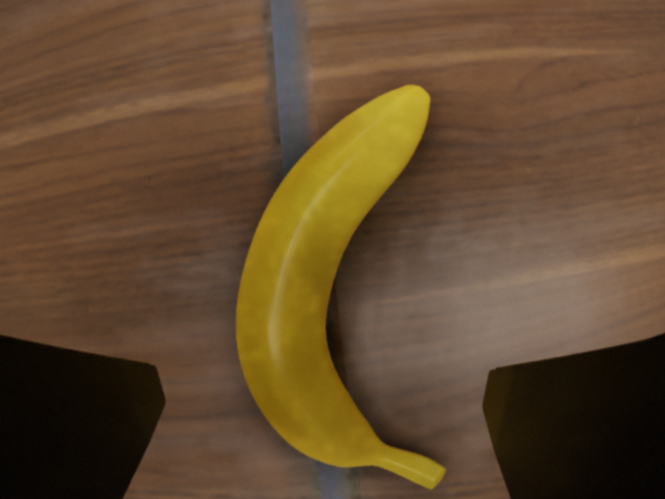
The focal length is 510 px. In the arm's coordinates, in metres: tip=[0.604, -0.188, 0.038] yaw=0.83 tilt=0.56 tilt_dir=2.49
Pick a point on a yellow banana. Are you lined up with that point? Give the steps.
Yellow banana: pixel (298, 231)
Where the gripper would land: (351, 344)
Offset right in the picture ≈ -0.018 m
Offset up in the picture ≈ 0.045 m
Picture right, in the arm's axes = (cos(yaw), sin(yaw)) = (cos(0.83), sin(0.83)) = (0.675, 0.738)
Picture up, in the arm's axes = (-sin(yaw), cos(yaw)) = (-0.738, 0.675)
Move = offset right × picture right + offset up × picture up = -0.018 × (0.675, 0.738) + 0.045 × (-0.738, 0.675) = (-0.045, 0.017) m
Goal = tip + move = (0.604, -0.188) + (-0.045, 0.017) = (0.559, -0.171) m
Length of the move = √((-0.045)² + 0.017²) = 0.048 m
Lined up (within 0.02 m)? 0.048 ≥ 0.02, so no
